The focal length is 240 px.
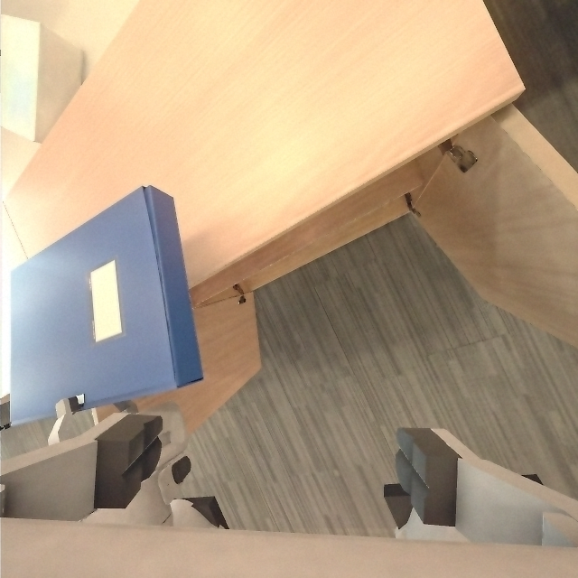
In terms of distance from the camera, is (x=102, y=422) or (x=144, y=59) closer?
(x=102, y=422)

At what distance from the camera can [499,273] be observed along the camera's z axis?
0.569 metres

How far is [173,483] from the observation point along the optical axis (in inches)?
11.63

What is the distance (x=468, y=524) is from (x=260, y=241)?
1.072ft

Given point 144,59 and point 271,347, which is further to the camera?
point 271,347

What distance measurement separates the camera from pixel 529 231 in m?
0.340

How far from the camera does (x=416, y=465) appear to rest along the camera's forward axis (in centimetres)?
6.8

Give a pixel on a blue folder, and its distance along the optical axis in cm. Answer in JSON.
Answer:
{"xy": [71, 321], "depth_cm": 31.1}

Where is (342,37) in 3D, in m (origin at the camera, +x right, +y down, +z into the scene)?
(0.060, -0.283, 0.273)

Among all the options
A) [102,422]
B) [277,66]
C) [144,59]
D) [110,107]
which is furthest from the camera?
[110,107]

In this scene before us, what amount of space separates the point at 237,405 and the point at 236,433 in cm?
21.5

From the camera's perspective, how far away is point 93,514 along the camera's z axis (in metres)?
0.234

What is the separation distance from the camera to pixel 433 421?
3.745 ft

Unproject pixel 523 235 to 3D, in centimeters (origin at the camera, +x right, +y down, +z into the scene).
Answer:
(34.8, -8.0, 36.1)

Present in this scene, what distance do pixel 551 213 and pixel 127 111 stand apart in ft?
2.022

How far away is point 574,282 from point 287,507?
188.9 cm

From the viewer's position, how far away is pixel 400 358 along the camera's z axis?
45.40 inches

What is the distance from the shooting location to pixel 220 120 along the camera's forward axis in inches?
13.54
